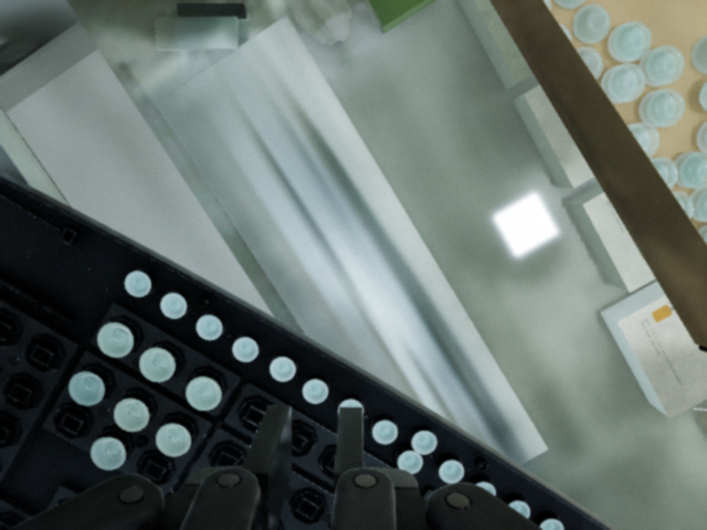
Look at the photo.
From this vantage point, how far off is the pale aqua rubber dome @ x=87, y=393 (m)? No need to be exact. Roughly 0.21m from the viewpoint.
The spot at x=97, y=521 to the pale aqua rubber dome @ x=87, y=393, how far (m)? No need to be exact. Looks like 0.12m.
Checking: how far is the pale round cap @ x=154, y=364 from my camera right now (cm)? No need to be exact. 20cm or so.
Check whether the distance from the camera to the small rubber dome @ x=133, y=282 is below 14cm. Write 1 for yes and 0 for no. 0
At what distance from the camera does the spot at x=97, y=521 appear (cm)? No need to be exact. The spot at x=97, y=521 sits about 10cm away.
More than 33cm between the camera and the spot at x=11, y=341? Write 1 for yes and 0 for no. 0
